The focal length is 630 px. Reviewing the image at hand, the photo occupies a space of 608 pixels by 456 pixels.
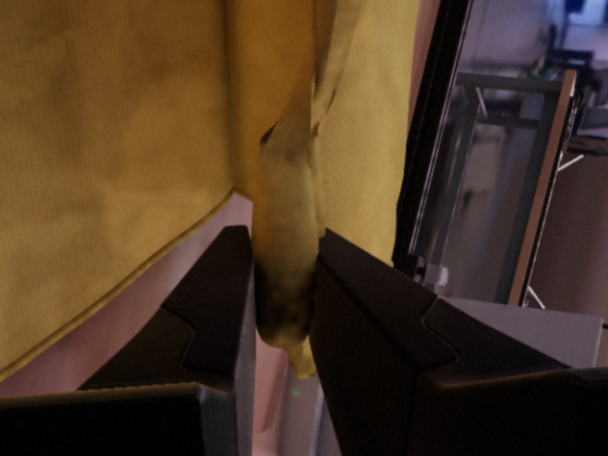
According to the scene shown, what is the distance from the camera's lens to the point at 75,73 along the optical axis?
5.67 inches

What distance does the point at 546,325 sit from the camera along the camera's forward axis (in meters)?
0.320

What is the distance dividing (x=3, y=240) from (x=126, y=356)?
0.280 feet

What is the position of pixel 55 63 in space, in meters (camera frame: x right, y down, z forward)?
(-0.055, -0.037, 0.138)

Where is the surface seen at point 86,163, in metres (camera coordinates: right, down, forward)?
(-0.053, -0.016, 0.152)

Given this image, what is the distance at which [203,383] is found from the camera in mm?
59

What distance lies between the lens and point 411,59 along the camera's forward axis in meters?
0.157

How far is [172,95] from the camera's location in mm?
182

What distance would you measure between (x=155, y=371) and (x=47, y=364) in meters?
0.118

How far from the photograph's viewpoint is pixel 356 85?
118 millimetres

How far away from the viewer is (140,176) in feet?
0.568

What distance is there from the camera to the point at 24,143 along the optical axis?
134 millimetres

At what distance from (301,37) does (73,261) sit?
8.8 centimetres

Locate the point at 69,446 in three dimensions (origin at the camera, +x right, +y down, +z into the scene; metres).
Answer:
(-0.014, 0.013, 0.037)

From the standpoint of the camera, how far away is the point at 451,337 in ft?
0.227

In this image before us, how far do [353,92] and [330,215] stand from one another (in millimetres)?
24

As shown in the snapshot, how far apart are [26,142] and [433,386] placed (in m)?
0.110
